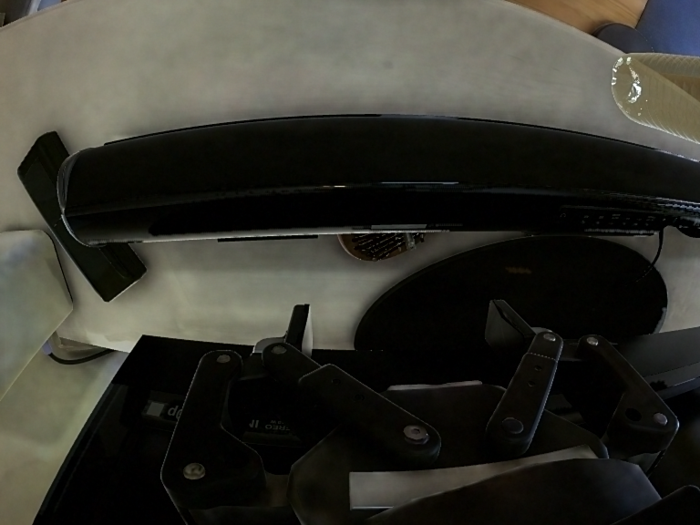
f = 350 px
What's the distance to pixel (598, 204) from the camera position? Somewhere near 167 mm.
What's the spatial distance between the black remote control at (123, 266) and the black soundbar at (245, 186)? Around 167 mm.
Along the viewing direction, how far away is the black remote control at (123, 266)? Somewhere near 246 mm.
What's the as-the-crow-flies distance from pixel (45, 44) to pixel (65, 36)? About 27 mm.
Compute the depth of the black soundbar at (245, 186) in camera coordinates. Depth: 161 mm.
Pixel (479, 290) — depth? It's roughly 284 mm from the lens.
